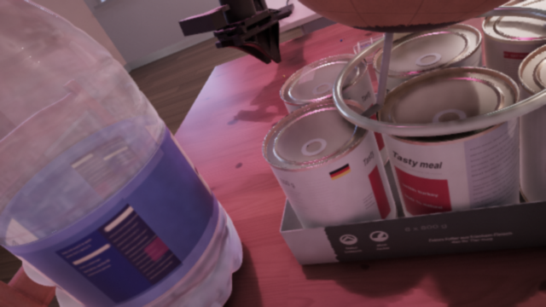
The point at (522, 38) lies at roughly 292 mm from the camera.
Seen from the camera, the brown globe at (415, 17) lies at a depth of 202 mm.
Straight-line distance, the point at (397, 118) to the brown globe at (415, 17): 92 mm.
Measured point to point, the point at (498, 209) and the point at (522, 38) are 147 mm apart.
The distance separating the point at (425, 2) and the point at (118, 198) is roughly 227 mm.
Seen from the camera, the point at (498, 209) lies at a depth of 256 mm.
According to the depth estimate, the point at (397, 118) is 277 mm from the camera.
